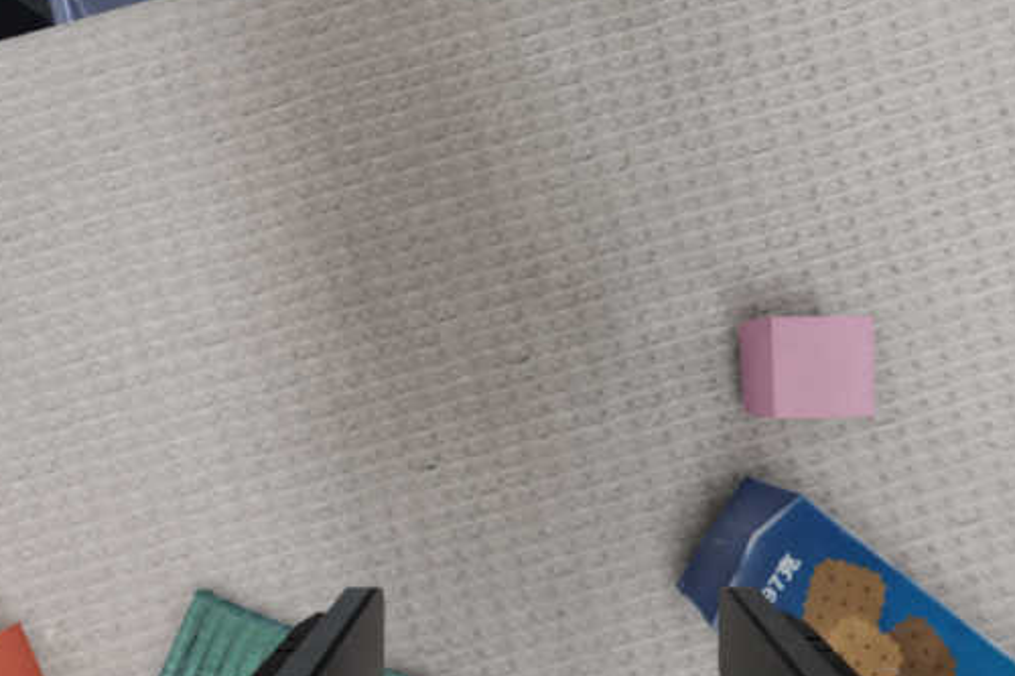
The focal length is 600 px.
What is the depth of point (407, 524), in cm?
23.5
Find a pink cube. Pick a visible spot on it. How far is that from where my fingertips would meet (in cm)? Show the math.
Where the fingertips would meet: at (551, 631), depth ~ 12.5 cm
Pink cube: at (825, 350), depth ~ 20.3 cm
Forward = object depth - fingertip depth = 20.3 - 12.5 = 7.8 cm
Right of the fingertips ~ 9.5 cm
Down from the fingertips ~ -5.8 cm
Distance = sqrt(forward**2 + right**2 + down**2) = sqrt(7.8**2 + 9.5**2 + (-5.8)**2) = 13.6 cm
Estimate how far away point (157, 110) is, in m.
0.240
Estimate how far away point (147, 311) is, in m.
0.238
